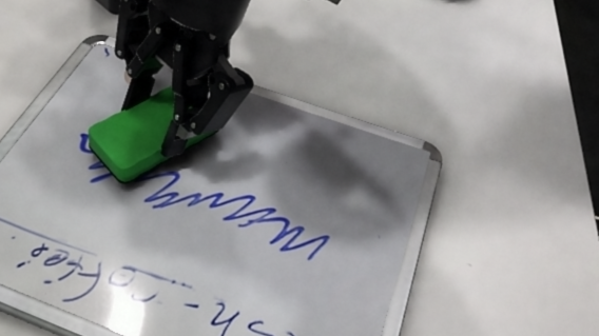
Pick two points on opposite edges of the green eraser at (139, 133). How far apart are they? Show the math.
True size ≈ 5.6 cm
Edge pixels: (127, 110), (156, 167)
Apparent size = √((156 - 127)² + (167 - 110)²) = 64 px
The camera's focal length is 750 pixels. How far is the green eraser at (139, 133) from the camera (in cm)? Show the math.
Depth = focal length × true size / apparent size = 750 × 5.6 / 64 = 65.6 cm
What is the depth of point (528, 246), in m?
0.633
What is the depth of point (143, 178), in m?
0.630
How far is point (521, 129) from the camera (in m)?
0.729
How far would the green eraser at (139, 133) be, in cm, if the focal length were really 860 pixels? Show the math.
Depth = focal length × true size / apparent size = 860 × 5.6 / 64 = 75.2 cm
